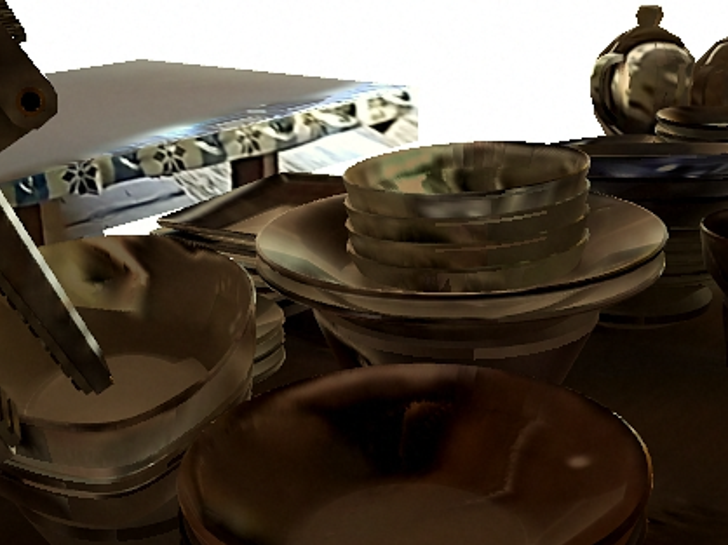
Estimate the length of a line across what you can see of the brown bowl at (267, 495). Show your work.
True size ≈ 13.0 cm
Edges: (177, 496), (649, 496)
Size in the image = 649 − 177 = 472 px
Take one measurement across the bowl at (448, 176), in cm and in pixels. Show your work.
True size ≈ 11.4 cm
Edges: (343, 179), (584, 179)
Size in the image = 584 − 343 = 241 px
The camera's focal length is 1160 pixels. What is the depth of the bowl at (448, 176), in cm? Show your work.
Depth = focal length × true size ÷ size in the image = 1160 × 11.4 ÷ 241 = 54.9 cm
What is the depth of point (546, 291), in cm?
46.0
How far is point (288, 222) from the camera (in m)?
0.586
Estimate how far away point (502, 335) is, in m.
0.497
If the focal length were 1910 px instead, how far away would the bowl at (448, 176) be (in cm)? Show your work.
Depth = focal length × true size ÷ size in the image = 1910 × 11.4 ÷ 241 = 90.3 cm
